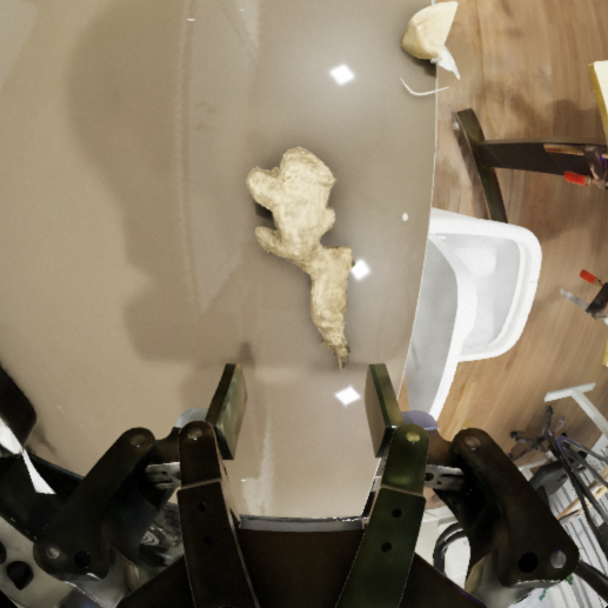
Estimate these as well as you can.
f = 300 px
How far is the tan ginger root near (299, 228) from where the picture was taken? Depth: 5.2 inches.
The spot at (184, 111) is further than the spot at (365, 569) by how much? The spot at (184, 111) sits 3.2 inches further back.
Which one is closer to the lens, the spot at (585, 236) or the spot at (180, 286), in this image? The nearer one is the spot at (180, 286).
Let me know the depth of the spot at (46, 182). The depth is 5.4 inches.
